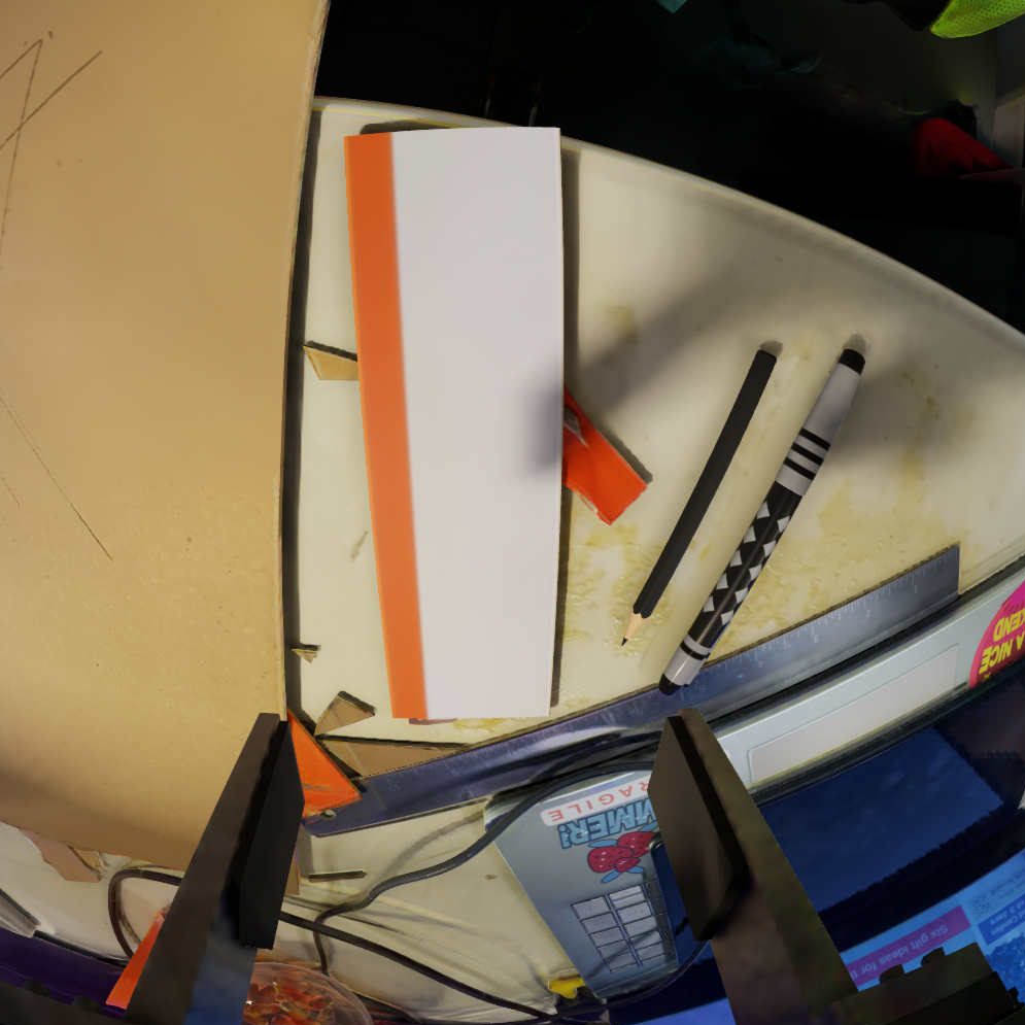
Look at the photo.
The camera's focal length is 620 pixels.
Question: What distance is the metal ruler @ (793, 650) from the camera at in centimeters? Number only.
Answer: 21.5

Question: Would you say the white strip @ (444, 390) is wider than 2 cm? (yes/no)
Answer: yes

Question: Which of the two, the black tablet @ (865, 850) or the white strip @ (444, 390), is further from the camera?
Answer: black tablet

